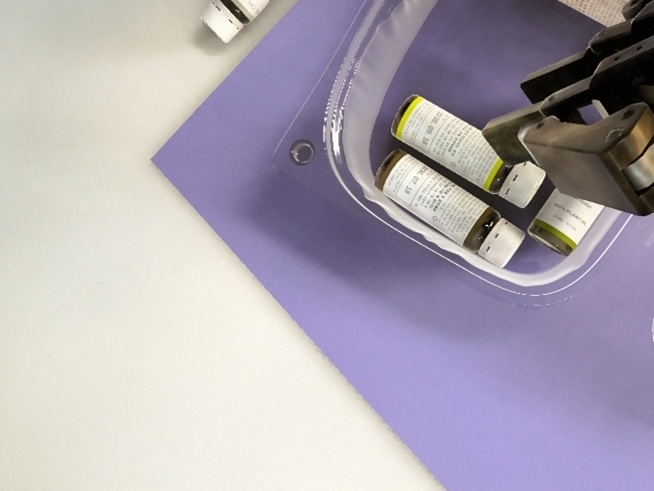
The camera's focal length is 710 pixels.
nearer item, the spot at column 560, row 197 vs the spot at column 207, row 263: the spot at column 560, row 197
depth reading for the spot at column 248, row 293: 0.400 m
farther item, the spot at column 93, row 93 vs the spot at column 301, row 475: the spot at column 93, row 93
